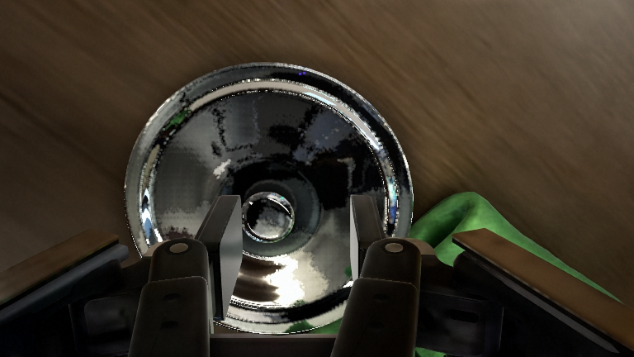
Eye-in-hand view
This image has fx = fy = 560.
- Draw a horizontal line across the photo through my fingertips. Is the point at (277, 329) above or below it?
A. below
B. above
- A
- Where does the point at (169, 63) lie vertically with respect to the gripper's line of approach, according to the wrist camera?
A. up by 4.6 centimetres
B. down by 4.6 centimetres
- A
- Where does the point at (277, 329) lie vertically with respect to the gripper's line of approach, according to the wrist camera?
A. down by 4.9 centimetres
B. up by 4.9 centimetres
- A
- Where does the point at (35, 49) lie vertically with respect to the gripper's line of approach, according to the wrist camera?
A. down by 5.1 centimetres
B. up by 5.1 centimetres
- B
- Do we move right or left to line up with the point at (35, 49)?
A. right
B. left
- B
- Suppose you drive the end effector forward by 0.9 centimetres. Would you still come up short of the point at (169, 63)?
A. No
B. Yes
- B
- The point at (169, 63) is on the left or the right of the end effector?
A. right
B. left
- B
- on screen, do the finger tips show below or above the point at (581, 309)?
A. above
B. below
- A
